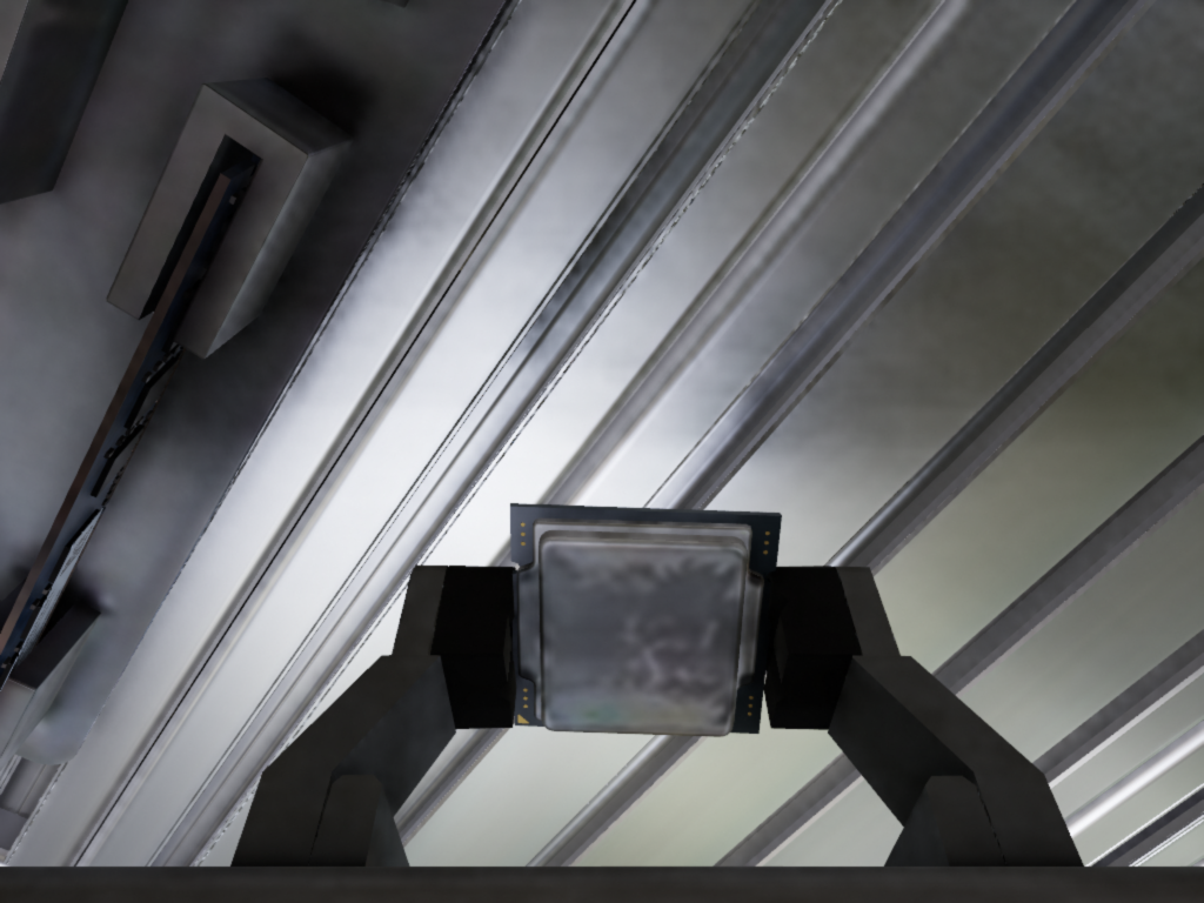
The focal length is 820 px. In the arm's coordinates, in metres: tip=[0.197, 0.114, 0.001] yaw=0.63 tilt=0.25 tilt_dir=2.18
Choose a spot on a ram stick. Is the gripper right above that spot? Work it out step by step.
Ram stick: at (223, 203)
Where the gripper would land: (629, 467)
Error right in the picture ≈ -0.054 m
Error up in the picture ≈ 0.057 m
Picture right, in the arm's axes = (cos(yaw), sin(yaw)) = (cos(0.63), sin(0.63)) = (0.808, 0.589)
Picture up, in the arm's axes = (-sin(yaw), cos(yaw)) = (-0.589, 0.808)
Move = error right × picture right + error up × picture up = -0.054 × (0.808, 0.589) + 0.057 × (-0.589, 0.808) = (-0.077, 0.014) m
Goal = tip + move = (0.197, 0.114) + (-0.077, 0.014) = (0.120, 0.128) m
Distance to move = √((-0.077)² + 0.014²) = 0.078 m
Lined up (within 0.02 m)? 0.078 ≥ 0.02, so no
